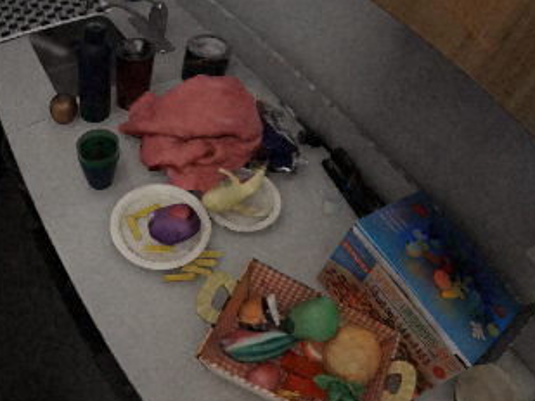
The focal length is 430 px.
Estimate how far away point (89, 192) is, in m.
0.734
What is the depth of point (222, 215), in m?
0.792
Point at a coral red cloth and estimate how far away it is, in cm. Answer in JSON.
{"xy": [167, 128], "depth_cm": 77.4}
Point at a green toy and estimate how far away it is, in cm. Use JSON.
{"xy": [315, 320], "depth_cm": 60.0}
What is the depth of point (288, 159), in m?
0.879
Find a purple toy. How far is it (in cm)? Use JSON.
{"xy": [179, 227], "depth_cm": 68.0}
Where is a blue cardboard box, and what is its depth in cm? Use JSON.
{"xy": [431, 263], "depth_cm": 63.3}
